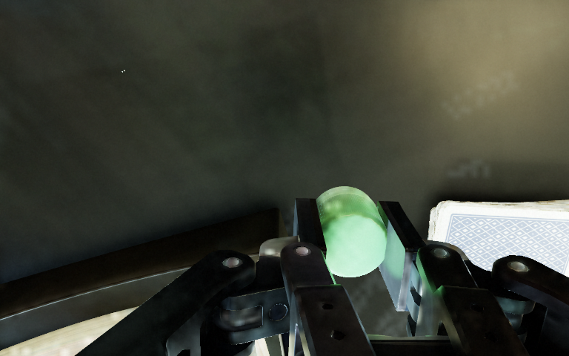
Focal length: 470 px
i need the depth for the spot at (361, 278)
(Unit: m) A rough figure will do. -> 0.30 m
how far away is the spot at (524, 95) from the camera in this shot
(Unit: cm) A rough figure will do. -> 26 cm
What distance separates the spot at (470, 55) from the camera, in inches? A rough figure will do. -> 10 in
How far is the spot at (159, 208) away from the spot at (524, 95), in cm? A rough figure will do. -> 22 cm
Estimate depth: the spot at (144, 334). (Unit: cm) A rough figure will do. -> 9 cm
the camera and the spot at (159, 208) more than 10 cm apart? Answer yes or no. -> Yes
